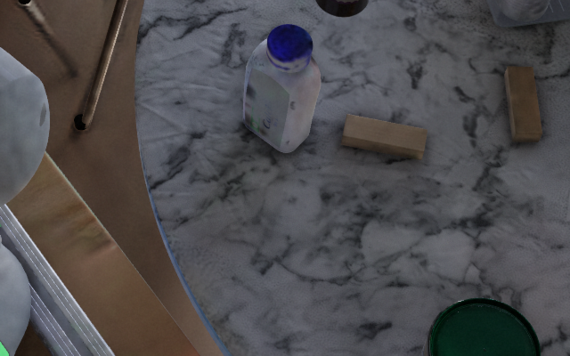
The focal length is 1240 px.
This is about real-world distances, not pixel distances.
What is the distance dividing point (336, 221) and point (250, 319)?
4.77 inches

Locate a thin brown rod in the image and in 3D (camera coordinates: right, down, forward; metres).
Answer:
(107, 51), at (-0.267, -0.191, 1.865)

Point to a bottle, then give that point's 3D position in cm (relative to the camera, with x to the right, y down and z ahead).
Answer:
(272, 95), at (-1.1, -7.0, 105.6)

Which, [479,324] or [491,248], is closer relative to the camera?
[479,324]

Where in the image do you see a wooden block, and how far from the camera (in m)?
[403,136], 1.121 m

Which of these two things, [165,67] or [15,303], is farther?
[165,67]

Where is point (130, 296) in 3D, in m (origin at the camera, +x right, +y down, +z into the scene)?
(-0.134, 0.103, 1.074)

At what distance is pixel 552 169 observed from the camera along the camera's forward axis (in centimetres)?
113.1

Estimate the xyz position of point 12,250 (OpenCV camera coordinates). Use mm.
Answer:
(-232, 62, 1059)

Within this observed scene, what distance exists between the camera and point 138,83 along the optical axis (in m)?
1.15

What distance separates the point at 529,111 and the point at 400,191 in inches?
5.74

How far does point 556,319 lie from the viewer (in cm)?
105.6

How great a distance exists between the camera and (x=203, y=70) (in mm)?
1163

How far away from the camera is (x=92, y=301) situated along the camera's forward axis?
3.509 feet

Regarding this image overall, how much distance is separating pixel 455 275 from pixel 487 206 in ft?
0.25

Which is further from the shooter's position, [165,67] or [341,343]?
[165,67]

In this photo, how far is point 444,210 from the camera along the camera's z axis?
1103mm

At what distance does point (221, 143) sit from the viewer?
1124 millimetres

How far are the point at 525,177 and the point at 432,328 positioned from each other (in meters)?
0.21

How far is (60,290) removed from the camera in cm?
103.1
